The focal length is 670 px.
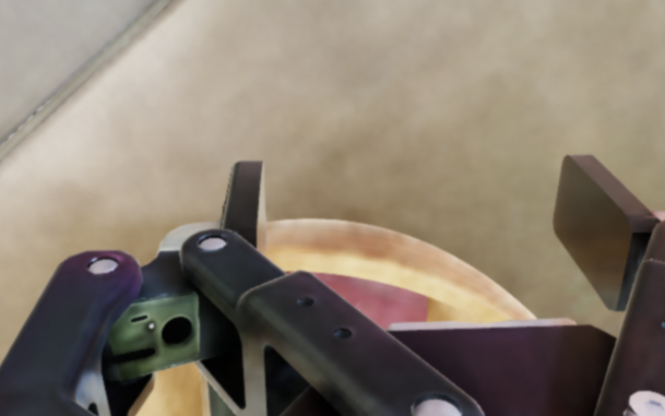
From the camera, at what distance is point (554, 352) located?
98 millimetres

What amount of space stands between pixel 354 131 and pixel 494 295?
0.14 m

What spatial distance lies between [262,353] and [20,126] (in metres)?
0.32

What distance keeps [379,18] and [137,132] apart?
144mm

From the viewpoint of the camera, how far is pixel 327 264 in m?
0.24

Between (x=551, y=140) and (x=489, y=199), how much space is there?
4.8 cm

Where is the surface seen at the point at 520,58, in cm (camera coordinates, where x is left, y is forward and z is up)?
(-9.9, 35.2, 7.9)

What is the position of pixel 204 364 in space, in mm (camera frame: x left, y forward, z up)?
(24, 125, -29)

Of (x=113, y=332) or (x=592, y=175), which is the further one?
(x=592, y=175)

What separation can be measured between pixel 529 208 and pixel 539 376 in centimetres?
31.3

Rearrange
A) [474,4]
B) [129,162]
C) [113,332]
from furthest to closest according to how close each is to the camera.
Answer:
[129,162] → [474,4] → [113,332]

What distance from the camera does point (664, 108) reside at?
14.57 inches

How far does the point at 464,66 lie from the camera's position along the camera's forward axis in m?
0.35

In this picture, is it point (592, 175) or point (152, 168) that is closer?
point (592, 175)

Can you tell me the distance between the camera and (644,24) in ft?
1.14

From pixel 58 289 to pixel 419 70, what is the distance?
275 millimetres

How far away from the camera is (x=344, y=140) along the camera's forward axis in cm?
36.6

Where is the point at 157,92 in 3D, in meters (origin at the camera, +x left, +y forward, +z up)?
(0.093, 0.356, 0.062)

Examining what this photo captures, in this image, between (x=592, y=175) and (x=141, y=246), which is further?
(x=141, y=246)

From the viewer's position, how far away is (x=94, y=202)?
376 mm

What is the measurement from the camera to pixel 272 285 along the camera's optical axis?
0.10m

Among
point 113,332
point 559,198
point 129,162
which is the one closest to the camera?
point 113,332

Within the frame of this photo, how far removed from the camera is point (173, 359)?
120 mm
